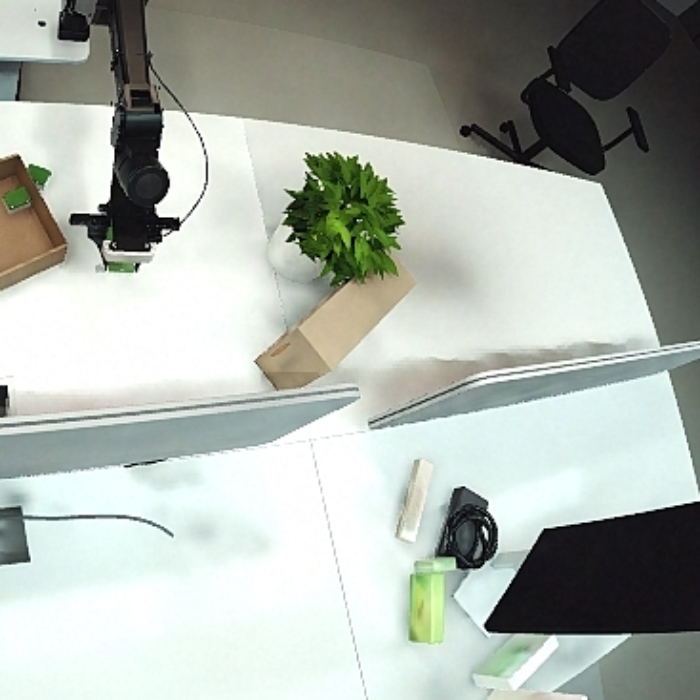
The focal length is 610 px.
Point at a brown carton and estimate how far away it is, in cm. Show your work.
Location: (283, 367)
Endpoints: (272, 383), (403, 267)
Apparent size = √((403 - 272)² + (383 - 267)²) = 175 px
Real size ≈ 31.5 cm
Depth = focal length · real size / apparent size = 610 · 31.5 / 175 = 109.8 cm
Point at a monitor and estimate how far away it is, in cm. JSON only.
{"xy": [613, 569], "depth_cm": 87.8}
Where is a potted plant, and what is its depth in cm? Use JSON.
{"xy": [348, 248], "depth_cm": 98.4}
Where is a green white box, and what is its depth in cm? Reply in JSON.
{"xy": [515, 660], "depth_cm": 104.5}
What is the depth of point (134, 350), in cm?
100.4
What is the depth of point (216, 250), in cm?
114.4
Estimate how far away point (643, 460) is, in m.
1.573
